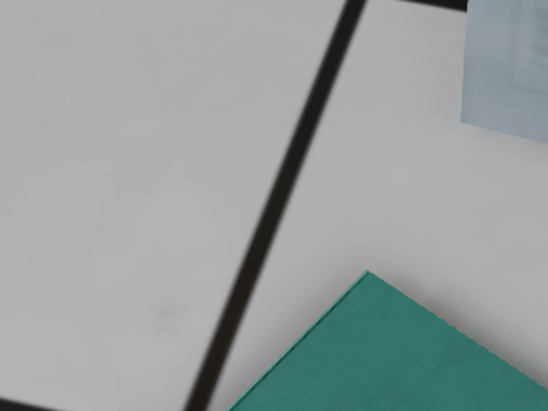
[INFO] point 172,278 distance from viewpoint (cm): 37.5
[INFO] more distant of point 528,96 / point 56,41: point 56,41
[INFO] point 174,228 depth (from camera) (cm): 38.2
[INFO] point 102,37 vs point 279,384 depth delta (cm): 7.5
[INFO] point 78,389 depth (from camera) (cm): 36.2
